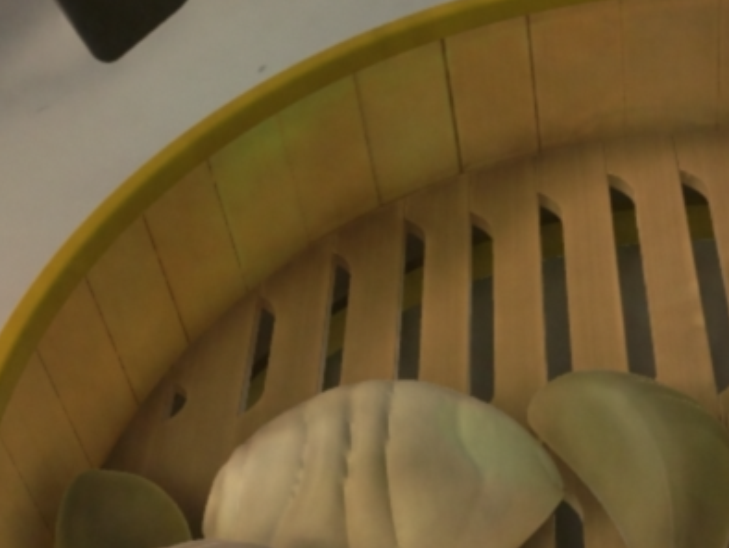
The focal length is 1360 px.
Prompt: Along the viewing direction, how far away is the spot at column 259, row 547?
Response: 181 millimeters

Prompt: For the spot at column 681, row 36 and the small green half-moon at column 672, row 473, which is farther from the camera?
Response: The spot at column 681, row 36

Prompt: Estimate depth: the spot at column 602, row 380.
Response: 211 millimeters

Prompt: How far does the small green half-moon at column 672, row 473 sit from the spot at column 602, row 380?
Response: 22 millimeters

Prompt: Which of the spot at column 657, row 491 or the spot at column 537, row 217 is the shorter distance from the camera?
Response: The spot at column 657, row 491

